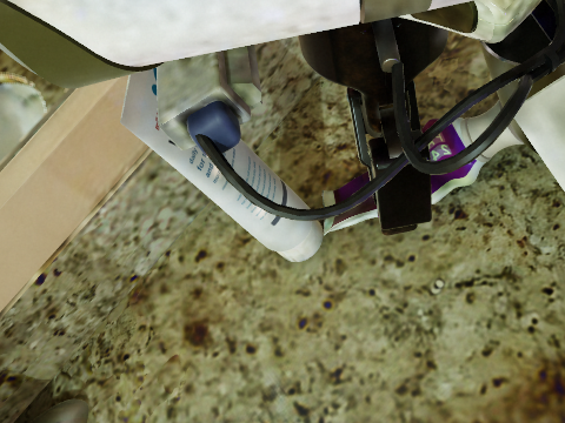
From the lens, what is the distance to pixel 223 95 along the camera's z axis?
0.297 metres

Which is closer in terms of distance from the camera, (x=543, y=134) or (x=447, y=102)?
(x=543, y=134)

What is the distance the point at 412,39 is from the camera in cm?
34.1

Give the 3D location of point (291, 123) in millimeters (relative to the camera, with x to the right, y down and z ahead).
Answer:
(7, -67, 576)

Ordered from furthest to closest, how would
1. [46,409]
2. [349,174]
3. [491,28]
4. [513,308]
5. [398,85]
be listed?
1. [46,409]
2. [349,174]
3. [513,308]
4. [398,85]
5. [491,28]

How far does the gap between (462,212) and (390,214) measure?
4.02 inches

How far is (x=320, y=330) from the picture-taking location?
18.92 inches

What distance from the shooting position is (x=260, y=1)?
19.2 centimetres

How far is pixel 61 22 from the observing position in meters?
0.187

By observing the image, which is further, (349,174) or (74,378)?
(74,378)

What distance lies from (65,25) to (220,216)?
0.382 metres

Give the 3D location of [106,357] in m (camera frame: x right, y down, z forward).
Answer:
(-0.130, 0.109, 0.558)

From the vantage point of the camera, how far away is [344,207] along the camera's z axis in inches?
11.92

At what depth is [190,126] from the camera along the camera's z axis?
0.301 metres

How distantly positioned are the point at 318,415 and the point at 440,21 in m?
0.258

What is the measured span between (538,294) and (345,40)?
0.190m

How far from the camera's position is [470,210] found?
469mm

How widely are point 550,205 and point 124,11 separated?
32.8 cm

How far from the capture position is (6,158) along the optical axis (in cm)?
47.7

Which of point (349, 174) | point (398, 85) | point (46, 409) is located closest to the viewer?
point (398, 85)

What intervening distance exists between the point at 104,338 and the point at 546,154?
370mm

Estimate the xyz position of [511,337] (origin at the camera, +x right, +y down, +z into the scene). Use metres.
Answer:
(0.128, 0.071, 0.420)

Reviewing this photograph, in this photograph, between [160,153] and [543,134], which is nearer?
[543,134]
